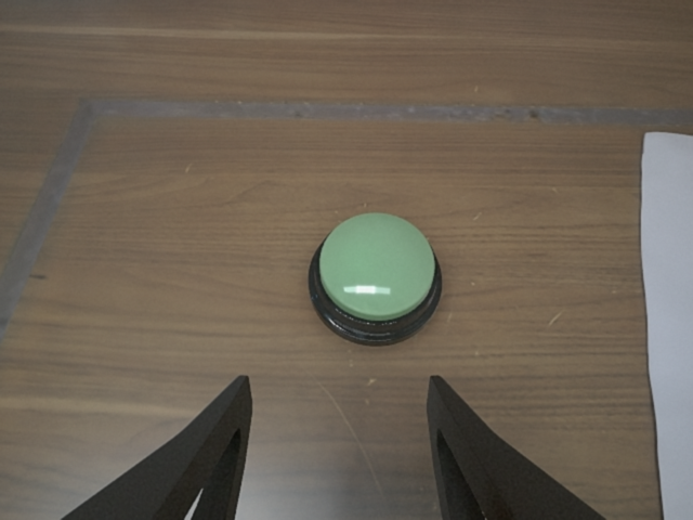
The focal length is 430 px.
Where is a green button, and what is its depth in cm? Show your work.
Position in the image: (391, 290)
Endpoints: (328, 234), (422, 328)
Size in pixels = sqrt((422 - 328)^2 + (328 - 234)^2) = 133 px
Actual size: about 8.3 cm
Distance = focal length * actual size / size in pixels = 430 * 8.3 / 133 = 26.8 cm
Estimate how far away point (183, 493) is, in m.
0.08
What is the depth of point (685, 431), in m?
0.24
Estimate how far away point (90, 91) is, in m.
0.38
